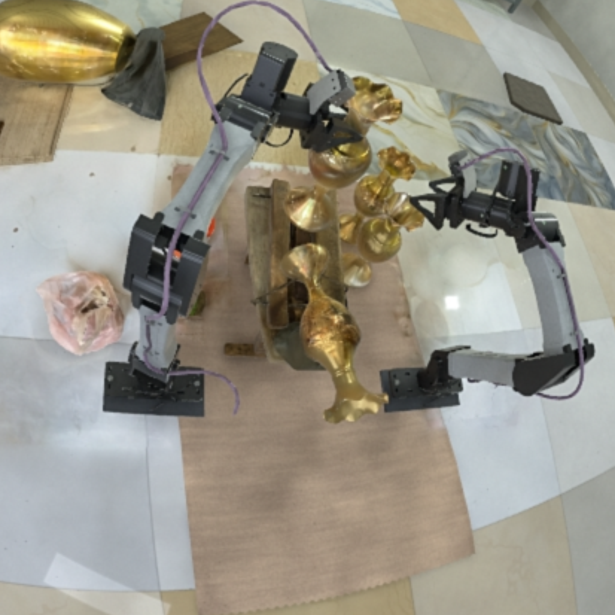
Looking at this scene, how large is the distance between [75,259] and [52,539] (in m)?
0.71

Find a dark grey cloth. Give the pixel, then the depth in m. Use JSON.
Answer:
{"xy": [143, 72], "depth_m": 1.258}

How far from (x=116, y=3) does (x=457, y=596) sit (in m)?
2.49

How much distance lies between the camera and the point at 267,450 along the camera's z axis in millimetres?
1044

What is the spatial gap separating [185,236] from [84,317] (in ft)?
1.84

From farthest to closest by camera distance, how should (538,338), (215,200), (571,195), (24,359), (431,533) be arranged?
(571,195)
(538,338)
(431,533)
(24,359)
(215,200)

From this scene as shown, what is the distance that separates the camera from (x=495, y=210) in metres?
0.72

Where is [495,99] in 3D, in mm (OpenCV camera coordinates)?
(994, -1071, 1998)

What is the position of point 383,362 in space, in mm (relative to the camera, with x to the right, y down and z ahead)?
(211, 156, 1226)

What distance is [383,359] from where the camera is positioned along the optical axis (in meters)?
1.23

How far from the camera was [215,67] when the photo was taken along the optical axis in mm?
1479

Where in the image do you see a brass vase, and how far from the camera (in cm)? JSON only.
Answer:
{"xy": [317, 209], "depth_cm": 89.4}

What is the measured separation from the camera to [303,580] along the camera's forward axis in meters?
0.94

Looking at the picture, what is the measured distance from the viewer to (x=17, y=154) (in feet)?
3.62

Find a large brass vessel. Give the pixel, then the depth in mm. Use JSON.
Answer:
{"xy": [3, 32], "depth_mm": 945}

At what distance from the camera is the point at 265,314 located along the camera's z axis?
939 millimetres

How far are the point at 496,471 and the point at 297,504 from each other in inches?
24.16

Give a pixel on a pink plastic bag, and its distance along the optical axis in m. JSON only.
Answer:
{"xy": [79, 308], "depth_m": 0.916}

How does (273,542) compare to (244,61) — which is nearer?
(273,542)

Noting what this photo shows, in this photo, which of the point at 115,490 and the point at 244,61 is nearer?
the point at 115,490

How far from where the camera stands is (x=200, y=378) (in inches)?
34.54
